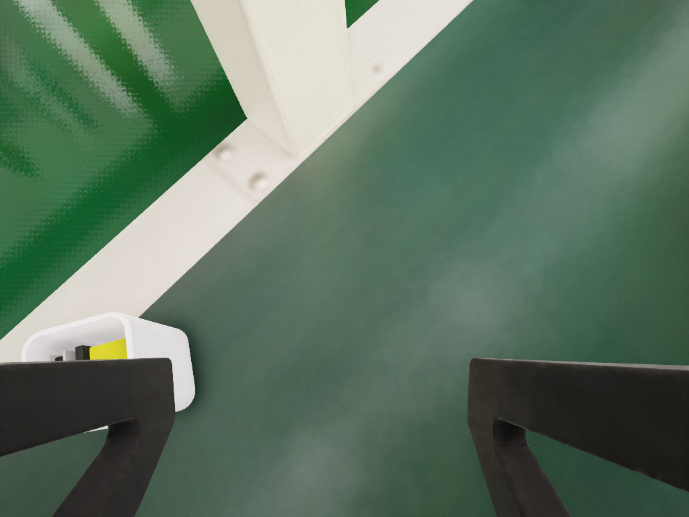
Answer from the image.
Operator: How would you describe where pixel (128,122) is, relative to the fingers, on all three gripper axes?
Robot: Left 0.112 metres; up 0.079 metres; forward 0.151 metres.
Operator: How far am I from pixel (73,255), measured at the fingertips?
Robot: 0.176 metres.
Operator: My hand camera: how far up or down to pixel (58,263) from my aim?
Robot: Up 0.007 metres.
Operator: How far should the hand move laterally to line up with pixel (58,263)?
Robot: Left 0.135 metres.
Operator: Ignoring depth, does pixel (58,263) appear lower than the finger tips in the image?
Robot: No.
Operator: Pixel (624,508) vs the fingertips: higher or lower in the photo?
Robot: Lower.
